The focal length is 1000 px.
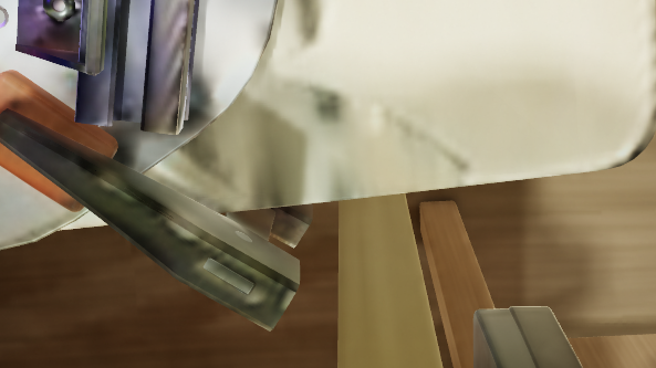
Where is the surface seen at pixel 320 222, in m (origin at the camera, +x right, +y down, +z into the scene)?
(-0.009, 0.043, 1.119)

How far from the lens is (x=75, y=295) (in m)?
1.146

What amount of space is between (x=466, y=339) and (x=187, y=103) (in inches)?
19.66

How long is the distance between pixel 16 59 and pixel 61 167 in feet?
0.132

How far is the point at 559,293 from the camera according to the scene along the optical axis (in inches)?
44.83

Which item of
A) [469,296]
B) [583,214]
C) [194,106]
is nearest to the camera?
[194,106]

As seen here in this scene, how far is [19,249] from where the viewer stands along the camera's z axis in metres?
1.131

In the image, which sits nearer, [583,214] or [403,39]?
[403,39]

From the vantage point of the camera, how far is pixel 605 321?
1.147 meters

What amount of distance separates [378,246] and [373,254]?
0.016 m

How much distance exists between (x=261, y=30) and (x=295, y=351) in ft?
2.932

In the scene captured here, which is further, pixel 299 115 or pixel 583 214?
pixel 583 214

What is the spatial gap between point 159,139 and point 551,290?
89.1cm

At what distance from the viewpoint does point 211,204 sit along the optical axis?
1.082 feet

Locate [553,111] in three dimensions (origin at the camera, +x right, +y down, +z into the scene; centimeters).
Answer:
(7.3, -2.3, 32.0)

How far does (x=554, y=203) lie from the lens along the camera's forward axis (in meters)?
1.109

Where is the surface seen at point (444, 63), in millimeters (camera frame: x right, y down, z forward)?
(37, -38, 316)

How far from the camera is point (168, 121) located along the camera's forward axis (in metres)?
0.289

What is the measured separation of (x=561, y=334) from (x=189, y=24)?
0.548 feet

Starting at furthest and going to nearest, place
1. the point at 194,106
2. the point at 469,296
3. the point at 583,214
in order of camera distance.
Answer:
the point at 583,214
the point at 469,296
the point at 194,106

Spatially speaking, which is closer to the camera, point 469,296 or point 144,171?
point 144,171

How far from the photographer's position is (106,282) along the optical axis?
3.744 ft

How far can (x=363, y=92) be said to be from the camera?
31.9 centimetres
